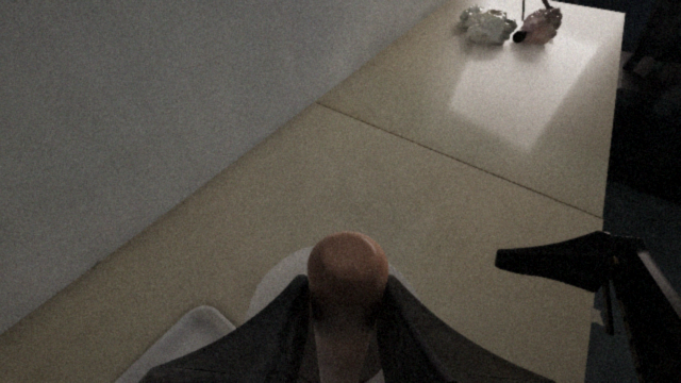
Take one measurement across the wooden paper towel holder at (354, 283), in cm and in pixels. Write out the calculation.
True span ≈ 2.3 cm
Edges: (312, 306), (379, 306)
Span in the image = 379 - 312 = 67 px
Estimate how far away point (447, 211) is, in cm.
55.2
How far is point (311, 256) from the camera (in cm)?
9.0
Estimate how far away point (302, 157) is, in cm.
64.1
